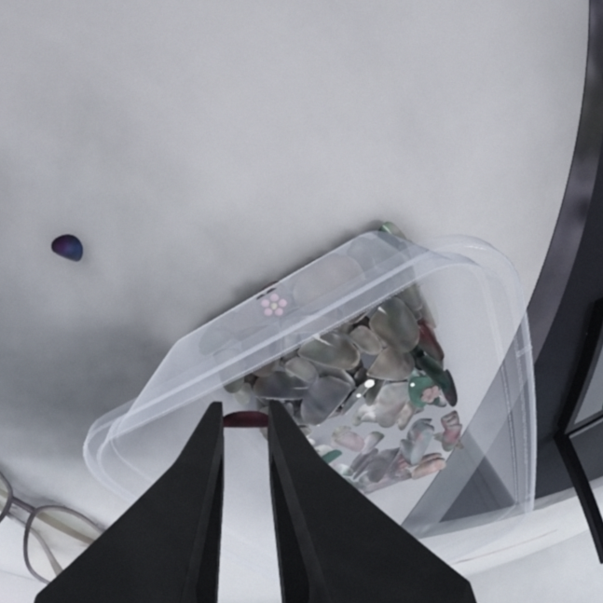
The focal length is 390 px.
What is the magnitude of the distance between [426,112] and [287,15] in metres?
0.048

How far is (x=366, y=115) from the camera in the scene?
0.100 meters

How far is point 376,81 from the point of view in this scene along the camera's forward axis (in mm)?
96

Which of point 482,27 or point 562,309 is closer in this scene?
point 482,27

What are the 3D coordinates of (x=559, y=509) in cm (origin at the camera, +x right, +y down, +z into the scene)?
(26.9, 20.1, 29.0)

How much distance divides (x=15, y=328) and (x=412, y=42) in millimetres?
165

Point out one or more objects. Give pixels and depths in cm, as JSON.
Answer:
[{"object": "eyeglasses", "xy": [47, 547], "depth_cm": 15.4}, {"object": "translucent grey half-oval", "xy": [315, 402], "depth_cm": 13.6}]

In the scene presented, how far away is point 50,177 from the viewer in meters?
0.093

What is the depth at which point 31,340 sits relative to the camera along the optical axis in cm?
11.9

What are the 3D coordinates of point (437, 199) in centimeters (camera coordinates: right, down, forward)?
(4.4, -3.2, 11.6)

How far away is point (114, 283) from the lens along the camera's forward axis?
11.4cm

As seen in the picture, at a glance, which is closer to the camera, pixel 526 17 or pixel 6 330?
pixel 526 17

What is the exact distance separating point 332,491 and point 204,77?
10.1 centimetres

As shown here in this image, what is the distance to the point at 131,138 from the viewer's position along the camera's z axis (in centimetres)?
9.3

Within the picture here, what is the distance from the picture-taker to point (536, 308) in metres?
0.145

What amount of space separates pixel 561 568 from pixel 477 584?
0.146m

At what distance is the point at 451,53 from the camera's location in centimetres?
9.3
